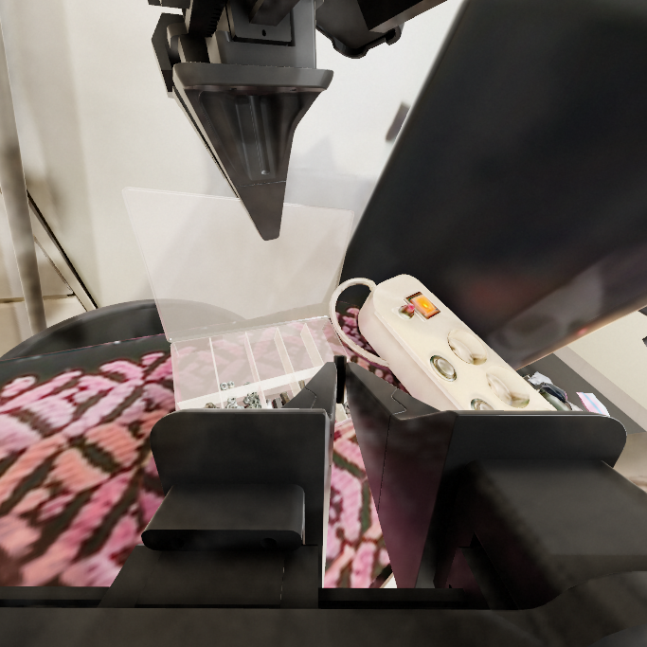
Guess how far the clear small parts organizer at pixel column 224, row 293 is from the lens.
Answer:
around 15.6 cm
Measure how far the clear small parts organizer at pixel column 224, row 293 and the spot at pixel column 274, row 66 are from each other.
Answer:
around 11.5 cm
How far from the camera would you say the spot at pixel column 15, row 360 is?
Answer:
around 15.6 cm
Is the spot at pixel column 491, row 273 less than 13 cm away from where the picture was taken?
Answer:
no
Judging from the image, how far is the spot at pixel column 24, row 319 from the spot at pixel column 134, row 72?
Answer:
around 50.2 cm
